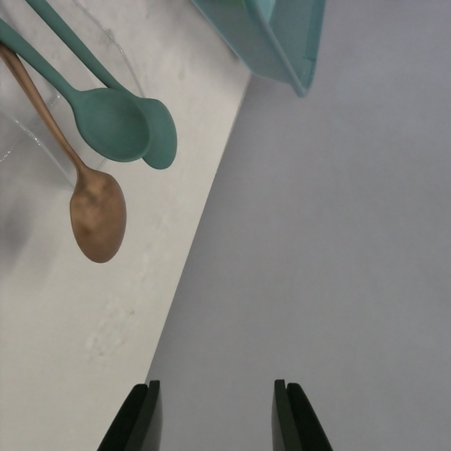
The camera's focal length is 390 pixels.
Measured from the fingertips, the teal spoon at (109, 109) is 17.5 cm away.
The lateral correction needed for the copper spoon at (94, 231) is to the left.
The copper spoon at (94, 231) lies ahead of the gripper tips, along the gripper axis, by 10.2 cm.
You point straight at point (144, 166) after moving 7.5 cm left and 3.9 cm up.
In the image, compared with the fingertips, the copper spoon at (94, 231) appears higher.
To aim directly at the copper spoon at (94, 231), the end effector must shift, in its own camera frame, up.
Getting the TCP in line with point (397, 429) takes 17.3 cm right and 21.3 cm down.
